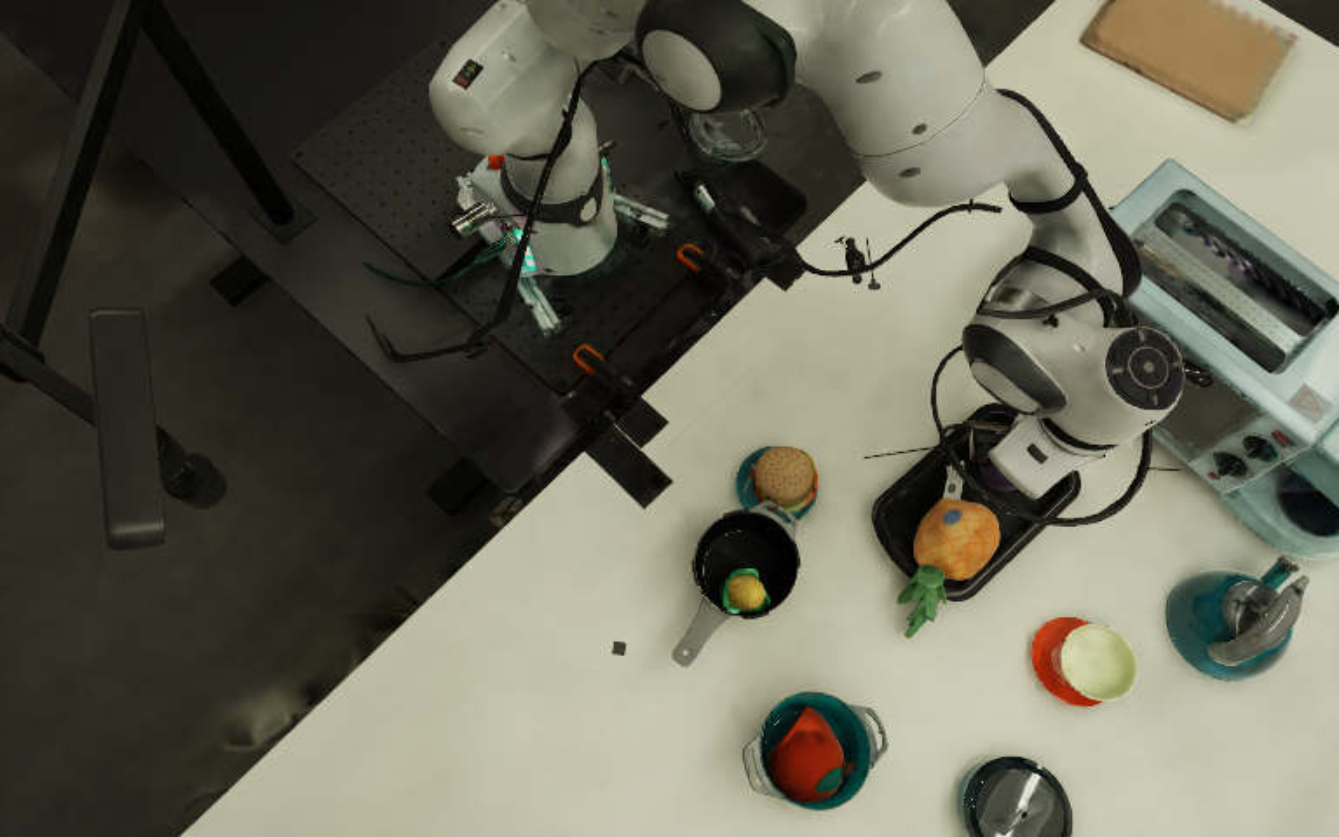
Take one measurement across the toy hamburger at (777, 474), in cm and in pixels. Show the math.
Physical span: about 8.3 cm
Edge pixels: (751, 465), (817, 488)
Apparent span = sqrt((817 - 751)^2 + (488 - 465)^2) = 70 px
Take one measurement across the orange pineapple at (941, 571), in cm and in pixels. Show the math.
Physical span: about 16.8 cm
Edge pixels: (910, 638), (974, 502)
Apparent span = sqrt((974 - 910)^2 + (638 - 502)^2) = 150 px
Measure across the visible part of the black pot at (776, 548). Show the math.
Physical span: about 10.3 cm
Edge pixels: (693, 576), (787, 597)
Apparent span = sqrt((787 - 693)^2 + (597 - 576)^2) = 96 px
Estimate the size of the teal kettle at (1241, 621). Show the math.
Physical span: about 14.1 cm
Edge pixels: (1169, 636), (1300, 610)
Apparent span = sqrt((1300 - 1169)^2 + (636 - 610)^2) = 134 px
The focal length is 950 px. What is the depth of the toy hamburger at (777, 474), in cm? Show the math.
Depth = focal length * physical span / apparent span = 950 * 8.3 / 70 = 112.6 cm
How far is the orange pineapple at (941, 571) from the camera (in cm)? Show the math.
Depth = focal length * physical span / apparent span = 950 * 16.8 / 150 = 106.4 cm
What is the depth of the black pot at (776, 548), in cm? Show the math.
Depth = focal length * physical span / apparent span = 950 * 10.3 / 96 = 101.9 cm
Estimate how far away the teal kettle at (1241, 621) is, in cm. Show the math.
Depth = focal length * physical span / apparent span = 950 * 14.1 / 134 = 100.0 cm
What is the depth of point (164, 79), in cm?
143.3
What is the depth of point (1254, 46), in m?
1.394
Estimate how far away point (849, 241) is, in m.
1.014
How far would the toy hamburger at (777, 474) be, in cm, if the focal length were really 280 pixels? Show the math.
Depth = focal length * physical span / apparent span = 280 * 8.3 / 70 = 33.2 cm
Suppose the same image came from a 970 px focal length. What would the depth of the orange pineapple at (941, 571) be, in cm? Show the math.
Depth = focal length * physical span / apparent span = 970 * 16.8 / 150 = 108.6 cm
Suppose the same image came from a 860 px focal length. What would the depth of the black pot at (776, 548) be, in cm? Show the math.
Depth = focal length * physical span / apparent span = 860 * 10.3 / 96 = 92.3 cm
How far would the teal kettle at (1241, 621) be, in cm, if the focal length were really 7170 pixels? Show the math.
Depth = focal length * physical span / apparent span = 7170 * 14.1 / 134 = 754.5 cm
